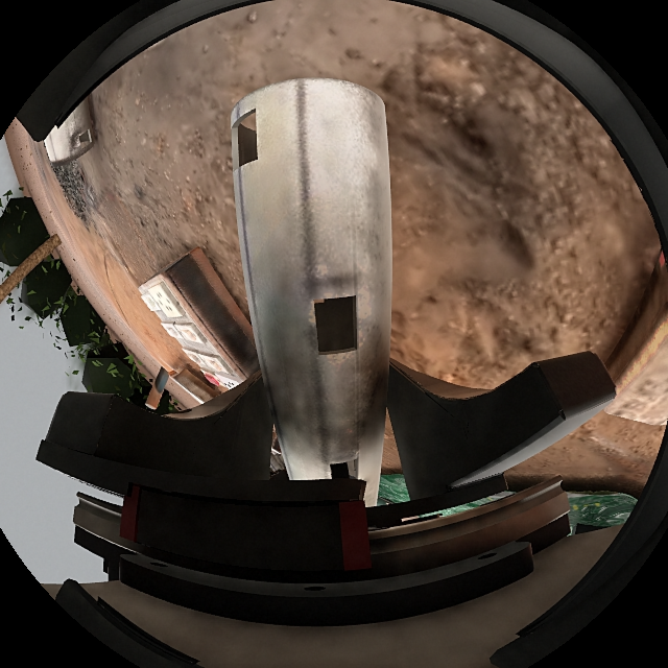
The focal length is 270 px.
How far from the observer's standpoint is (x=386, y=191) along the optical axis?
8.0cm

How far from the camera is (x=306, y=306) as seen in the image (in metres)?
0.08

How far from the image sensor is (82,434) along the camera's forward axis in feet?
0.09

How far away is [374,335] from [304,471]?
0.08m

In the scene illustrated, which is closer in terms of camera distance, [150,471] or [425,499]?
[150,471]

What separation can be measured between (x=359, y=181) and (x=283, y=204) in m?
0.02

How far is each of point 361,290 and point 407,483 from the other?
3.45 inches

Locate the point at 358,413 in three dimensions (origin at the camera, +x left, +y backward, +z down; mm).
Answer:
(-10, -104, 32)

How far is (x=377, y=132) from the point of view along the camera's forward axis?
0.224ft

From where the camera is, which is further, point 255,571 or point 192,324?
point 192,324

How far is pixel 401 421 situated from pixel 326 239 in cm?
8.1

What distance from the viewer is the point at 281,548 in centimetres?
2.1

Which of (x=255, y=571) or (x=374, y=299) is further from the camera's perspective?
(x=374, y=299)

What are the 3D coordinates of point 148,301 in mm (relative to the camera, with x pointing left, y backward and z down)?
(218, -259, -39)

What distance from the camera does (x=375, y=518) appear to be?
0.06 m

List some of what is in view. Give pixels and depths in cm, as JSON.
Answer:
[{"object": "switch box", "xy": [191, 307], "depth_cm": 22.8}]

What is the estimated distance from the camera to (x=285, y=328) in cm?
8.7

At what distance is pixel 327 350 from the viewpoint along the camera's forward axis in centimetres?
15.5
